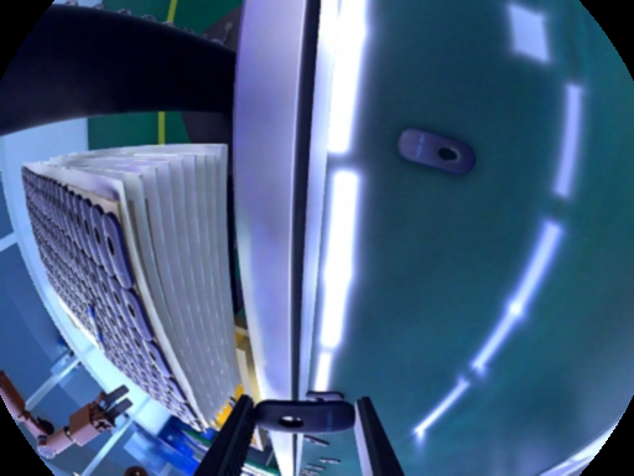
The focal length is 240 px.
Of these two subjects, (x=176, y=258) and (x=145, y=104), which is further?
(x=145, y=104)

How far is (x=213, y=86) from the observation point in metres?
0.349

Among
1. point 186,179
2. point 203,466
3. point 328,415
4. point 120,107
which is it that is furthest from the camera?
point 120,107

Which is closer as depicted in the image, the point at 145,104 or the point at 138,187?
the point at 138,187

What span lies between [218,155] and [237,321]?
20.7 cm

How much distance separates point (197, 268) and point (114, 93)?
0.253 meters

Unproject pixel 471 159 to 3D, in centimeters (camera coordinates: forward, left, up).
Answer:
(13.6, -10.4, 5.3)

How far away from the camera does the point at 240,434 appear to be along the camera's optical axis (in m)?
0.080

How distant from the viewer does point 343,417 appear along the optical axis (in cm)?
10.3

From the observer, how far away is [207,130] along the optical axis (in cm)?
60.3

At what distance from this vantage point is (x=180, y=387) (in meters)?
0.193

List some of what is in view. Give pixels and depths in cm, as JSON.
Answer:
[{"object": "blue-purple oblong slab", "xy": [143, 330], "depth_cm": 15.0}]

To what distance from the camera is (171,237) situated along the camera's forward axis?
159 mm

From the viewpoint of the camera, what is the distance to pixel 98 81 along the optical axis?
154 mm

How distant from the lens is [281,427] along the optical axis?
10.2 centimetres

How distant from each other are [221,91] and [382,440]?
1.689ft

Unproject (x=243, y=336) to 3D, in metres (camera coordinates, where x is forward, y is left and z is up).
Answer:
(0.290, 0.096, -0.128)

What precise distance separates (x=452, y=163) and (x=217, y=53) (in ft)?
1.385
